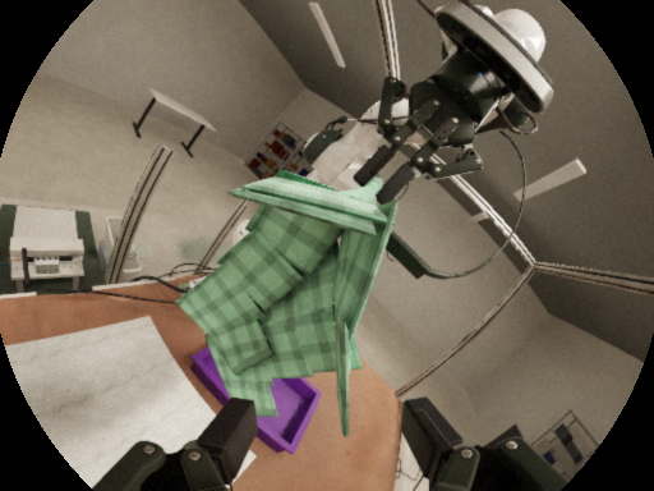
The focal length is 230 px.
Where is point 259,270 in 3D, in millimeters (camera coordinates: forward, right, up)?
(281, -84, -31)

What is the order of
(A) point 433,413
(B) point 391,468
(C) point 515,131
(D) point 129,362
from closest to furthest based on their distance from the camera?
(A) point 433,413, (C) point 515,131, (D) point 129,362, (B) point 391,468

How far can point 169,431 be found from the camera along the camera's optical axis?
0.940 ft

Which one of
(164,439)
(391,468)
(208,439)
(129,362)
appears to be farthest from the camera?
(391,468)

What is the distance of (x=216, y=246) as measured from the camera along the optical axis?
1.233 metres

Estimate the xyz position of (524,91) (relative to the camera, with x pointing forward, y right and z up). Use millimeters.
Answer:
(112, 163, 127)

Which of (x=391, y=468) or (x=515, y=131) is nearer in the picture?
(x=515, y=131)

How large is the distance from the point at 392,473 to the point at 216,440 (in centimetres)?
108.1

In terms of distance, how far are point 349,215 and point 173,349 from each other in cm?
68.4

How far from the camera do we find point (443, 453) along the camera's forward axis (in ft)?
0.185

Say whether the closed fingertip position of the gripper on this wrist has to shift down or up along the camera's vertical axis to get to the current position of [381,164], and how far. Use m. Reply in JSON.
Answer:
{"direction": "up", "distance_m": 0.173}

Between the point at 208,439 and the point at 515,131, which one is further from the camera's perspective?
the point at 515,131

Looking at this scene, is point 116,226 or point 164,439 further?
point 116,226

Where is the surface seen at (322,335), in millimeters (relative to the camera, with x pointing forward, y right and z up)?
(265, -5, -108)

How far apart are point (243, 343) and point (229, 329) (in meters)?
0.032

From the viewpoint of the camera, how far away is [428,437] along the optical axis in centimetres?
6.9

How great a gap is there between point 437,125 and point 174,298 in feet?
2.800

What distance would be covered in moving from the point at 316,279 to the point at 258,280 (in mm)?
74

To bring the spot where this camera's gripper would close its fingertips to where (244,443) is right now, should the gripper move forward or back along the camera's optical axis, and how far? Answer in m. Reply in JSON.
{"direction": "back", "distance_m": 0.038}

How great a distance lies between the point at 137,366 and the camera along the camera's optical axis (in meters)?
0.344

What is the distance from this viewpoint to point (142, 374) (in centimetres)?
34.1

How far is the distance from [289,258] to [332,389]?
884 mm

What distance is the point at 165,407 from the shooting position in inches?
12.81

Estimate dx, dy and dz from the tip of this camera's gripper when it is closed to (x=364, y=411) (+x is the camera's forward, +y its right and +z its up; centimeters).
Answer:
(78.1, 17.6, -68.2)

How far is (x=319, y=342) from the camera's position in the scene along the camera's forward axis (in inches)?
10.47

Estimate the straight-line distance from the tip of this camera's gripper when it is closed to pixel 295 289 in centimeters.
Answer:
18.9

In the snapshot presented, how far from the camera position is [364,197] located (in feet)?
0.579
